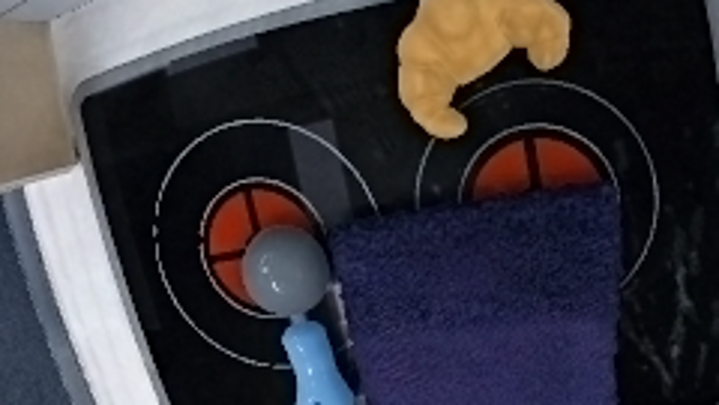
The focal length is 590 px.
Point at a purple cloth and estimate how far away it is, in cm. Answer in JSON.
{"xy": [462, 334], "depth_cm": 22.0}
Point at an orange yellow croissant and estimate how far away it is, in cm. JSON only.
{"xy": [447, 43], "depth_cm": 17.8}
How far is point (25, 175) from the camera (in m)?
0.20
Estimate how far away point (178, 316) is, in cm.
25.0
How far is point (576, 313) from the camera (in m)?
0.21
